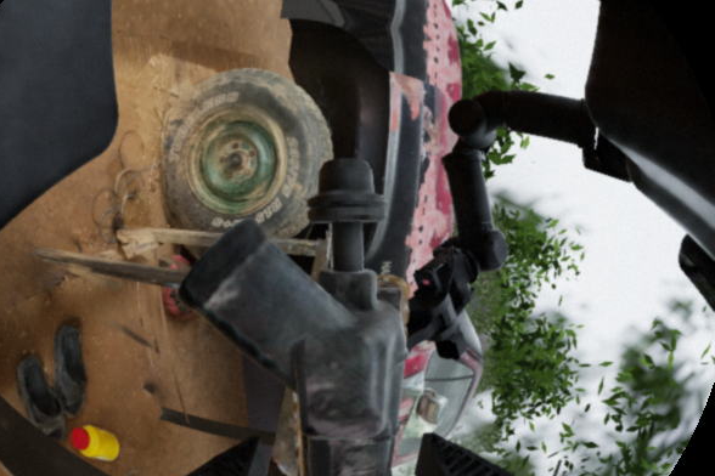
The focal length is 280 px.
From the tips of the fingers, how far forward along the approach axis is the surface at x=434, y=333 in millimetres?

Roughly 264mm.

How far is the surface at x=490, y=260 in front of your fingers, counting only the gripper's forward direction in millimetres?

Roughly 334mm.

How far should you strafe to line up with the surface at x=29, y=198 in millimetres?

383mm left.

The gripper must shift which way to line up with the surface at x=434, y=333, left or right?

Right.

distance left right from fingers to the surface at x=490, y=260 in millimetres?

282mm right.

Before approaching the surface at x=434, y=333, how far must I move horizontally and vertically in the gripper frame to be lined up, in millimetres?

149mm right, then 40mm down.

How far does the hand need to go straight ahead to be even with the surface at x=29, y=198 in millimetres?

Roughly 112mm.

